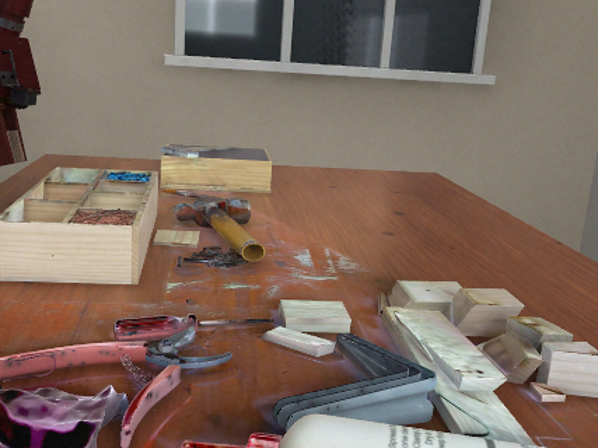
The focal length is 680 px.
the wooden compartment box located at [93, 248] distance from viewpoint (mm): 677
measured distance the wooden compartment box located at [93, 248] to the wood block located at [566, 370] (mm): 447
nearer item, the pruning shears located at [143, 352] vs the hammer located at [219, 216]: pruning shears
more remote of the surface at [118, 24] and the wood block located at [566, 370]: surface at [118, 24]
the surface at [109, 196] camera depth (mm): 827
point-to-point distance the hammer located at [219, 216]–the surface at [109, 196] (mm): 143
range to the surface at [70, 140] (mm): 2697
